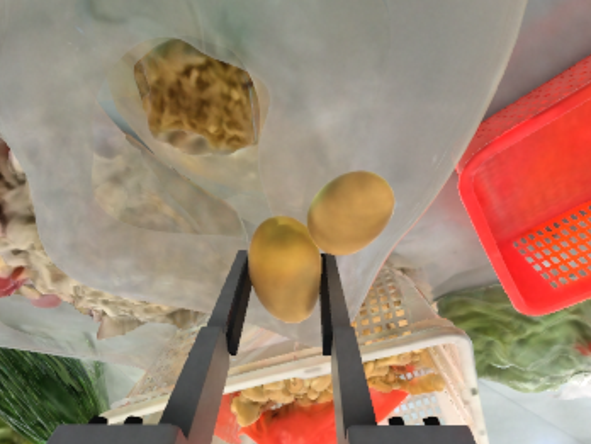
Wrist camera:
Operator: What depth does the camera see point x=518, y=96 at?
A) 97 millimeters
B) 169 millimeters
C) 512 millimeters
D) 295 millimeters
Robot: D
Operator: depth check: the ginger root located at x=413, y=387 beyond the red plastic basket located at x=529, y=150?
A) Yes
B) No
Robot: A
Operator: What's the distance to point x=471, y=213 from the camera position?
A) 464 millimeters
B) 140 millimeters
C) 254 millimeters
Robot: C
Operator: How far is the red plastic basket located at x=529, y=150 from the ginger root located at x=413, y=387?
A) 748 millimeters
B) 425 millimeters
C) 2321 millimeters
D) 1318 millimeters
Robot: B
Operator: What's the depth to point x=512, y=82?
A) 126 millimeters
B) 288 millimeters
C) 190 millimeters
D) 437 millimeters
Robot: B
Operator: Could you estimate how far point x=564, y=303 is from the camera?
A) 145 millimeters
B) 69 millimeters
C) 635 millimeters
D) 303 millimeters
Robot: D
